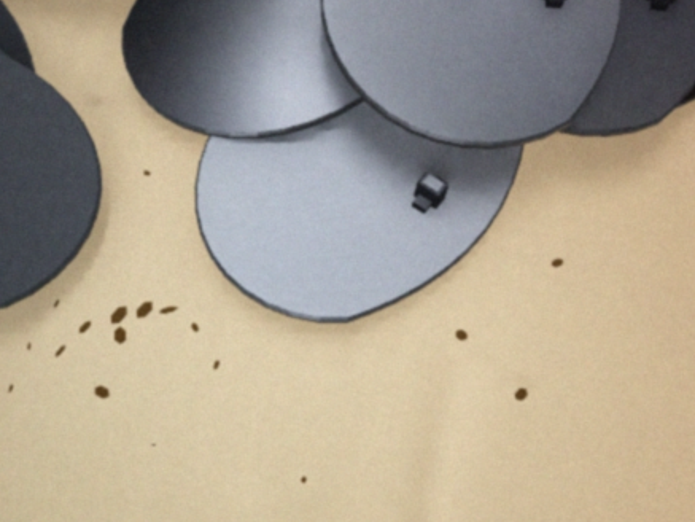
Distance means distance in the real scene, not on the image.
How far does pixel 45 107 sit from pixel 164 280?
41 mm

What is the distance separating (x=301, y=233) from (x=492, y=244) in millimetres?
35

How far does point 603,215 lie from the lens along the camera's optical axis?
0.12 meters

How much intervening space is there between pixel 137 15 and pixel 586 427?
0.11 meters

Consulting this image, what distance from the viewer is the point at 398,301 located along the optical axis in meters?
0.11

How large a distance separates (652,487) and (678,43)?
0.258 ft

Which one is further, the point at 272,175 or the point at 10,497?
the point at 272,175

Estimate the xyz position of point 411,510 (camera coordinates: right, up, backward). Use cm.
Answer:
(0.9, -3.8, -9.7)

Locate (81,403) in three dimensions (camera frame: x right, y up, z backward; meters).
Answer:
(-0.044, -0.023, -0.101)

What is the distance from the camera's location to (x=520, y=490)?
3.90 inches

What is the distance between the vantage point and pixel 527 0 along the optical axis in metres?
0.12

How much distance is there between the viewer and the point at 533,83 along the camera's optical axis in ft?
0.38

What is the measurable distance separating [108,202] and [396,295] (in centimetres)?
5.7

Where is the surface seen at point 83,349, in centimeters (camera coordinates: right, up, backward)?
(-4.5, -1.5, -10.5)

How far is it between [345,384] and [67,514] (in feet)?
0.16

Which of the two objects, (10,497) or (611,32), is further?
(611,32)

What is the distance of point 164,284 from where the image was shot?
11.1cm

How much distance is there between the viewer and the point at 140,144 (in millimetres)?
123

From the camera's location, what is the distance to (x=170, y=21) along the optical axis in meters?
0.13

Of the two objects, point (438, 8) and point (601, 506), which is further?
point (438, 8)

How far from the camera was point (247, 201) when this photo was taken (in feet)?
0.38
